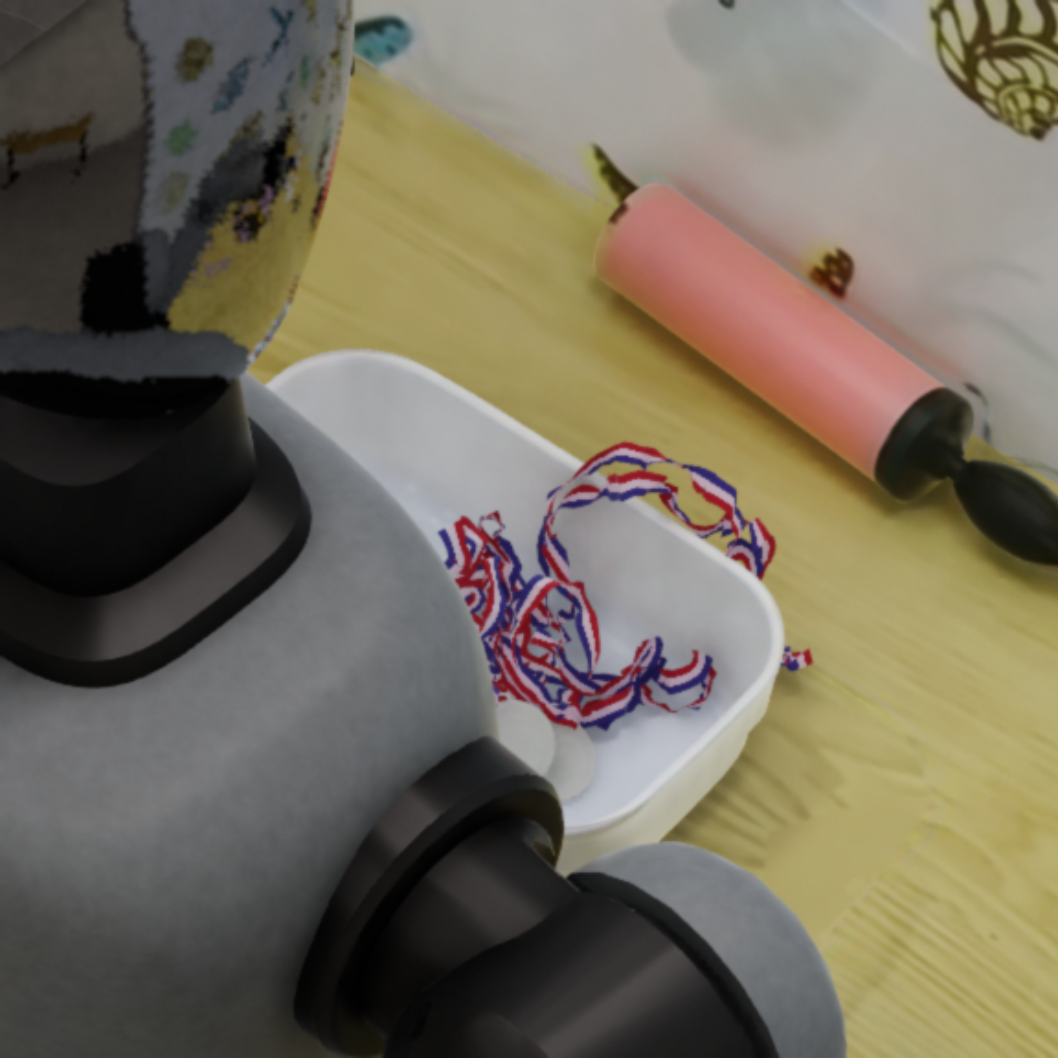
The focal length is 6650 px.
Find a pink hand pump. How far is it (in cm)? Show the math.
Pixel: (889, 430)
Opposite edges: (850, 462), (918, 367)
Size in the image = sqrt((918 - 850)^2 + (462 - 367)^2) = 117 px
True size ≈ 4.9 cm
Depth = focal length * true size / size in the image = 6650 * 4.9 / 117 = 278.5 cm
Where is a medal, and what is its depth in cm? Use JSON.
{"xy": [616, 686], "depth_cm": 266.4}
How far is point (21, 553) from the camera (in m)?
1.919
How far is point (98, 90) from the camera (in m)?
1.743
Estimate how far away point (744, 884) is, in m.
1.945
